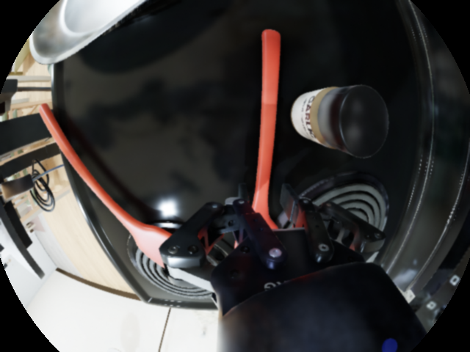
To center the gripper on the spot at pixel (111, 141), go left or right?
left
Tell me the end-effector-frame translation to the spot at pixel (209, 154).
left 5.3 cm, up 3.7 cm and forward 0.8 cm
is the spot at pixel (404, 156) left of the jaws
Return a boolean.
false
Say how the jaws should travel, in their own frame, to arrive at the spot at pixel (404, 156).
right 21.7 cm, up 4.5 cm and forward 0.5 cm
